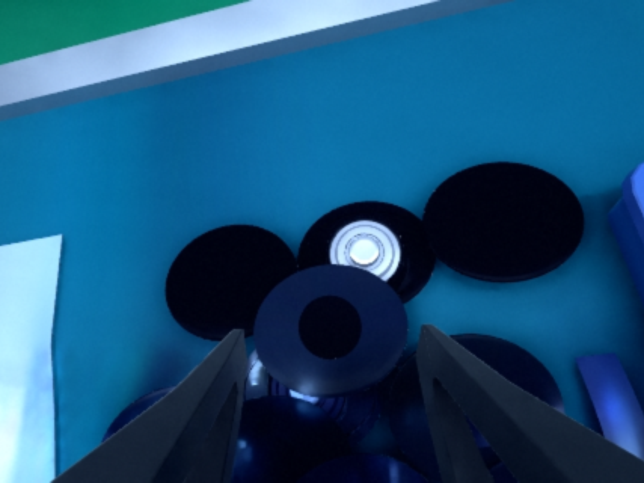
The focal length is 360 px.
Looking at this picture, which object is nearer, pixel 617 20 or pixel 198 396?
pixel 198 396

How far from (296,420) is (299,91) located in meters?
0.21

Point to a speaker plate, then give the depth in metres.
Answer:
(334, 352), 0.183 metres

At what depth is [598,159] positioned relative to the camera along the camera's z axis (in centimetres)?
21.4

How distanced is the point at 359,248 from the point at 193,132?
6.08 inches

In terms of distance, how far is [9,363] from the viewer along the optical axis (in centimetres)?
22.5

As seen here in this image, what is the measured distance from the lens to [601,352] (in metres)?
0.18

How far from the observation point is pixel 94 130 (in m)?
0.27

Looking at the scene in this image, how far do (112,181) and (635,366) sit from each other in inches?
13.19

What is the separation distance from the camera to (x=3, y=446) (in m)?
0.21

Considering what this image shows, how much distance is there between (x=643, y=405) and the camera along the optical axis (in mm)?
177

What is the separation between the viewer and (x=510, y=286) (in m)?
0.20

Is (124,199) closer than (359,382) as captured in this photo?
No

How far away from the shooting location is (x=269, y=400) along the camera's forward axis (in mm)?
174

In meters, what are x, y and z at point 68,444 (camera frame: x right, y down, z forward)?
(-0.151, 0.120, 0.207)

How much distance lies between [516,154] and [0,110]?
0.39m

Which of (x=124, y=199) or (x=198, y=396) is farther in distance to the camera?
(x=124, y=199)

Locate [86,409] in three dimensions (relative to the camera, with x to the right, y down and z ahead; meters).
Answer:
(-0.143, 0.102, 0.212)
